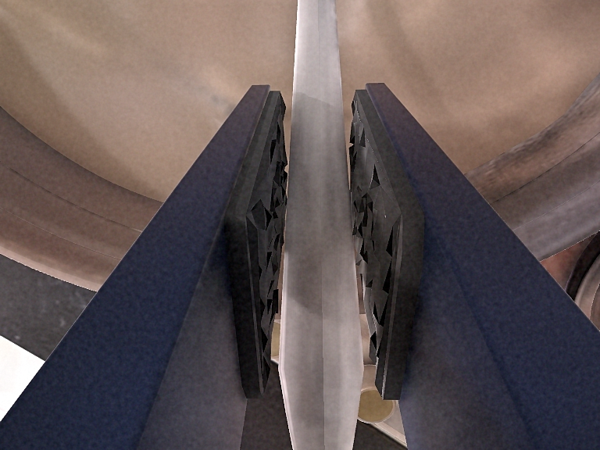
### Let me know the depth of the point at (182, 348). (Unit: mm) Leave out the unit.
27

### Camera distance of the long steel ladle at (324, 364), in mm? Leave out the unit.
73

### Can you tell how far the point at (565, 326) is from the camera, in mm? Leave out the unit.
26

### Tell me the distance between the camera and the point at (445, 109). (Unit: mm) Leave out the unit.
123

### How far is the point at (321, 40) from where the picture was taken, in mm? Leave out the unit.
93

